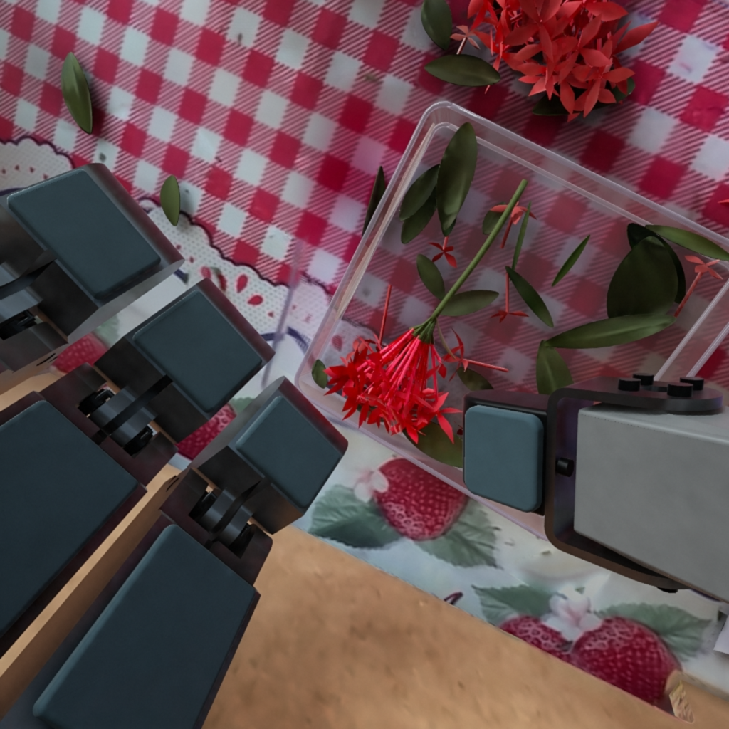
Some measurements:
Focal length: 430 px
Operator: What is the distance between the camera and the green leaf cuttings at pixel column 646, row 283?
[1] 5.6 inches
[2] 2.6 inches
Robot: [1]
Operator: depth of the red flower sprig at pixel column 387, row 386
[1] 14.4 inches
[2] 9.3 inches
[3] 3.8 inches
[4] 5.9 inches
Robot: [4]
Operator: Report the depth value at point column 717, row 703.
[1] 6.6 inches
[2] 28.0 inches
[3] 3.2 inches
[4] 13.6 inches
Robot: [1]
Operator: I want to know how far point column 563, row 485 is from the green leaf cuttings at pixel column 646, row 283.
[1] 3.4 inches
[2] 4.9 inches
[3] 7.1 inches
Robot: [1]
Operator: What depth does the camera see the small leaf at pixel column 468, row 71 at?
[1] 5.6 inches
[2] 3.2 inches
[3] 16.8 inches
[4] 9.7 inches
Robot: [1]
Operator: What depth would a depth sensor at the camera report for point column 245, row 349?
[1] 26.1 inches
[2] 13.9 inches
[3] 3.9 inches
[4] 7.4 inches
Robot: [3]
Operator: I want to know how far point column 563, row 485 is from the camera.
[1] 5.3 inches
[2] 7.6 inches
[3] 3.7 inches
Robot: [3]
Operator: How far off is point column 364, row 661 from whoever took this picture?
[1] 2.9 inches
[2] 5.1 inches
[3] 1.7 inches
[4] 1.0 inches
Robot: [2]
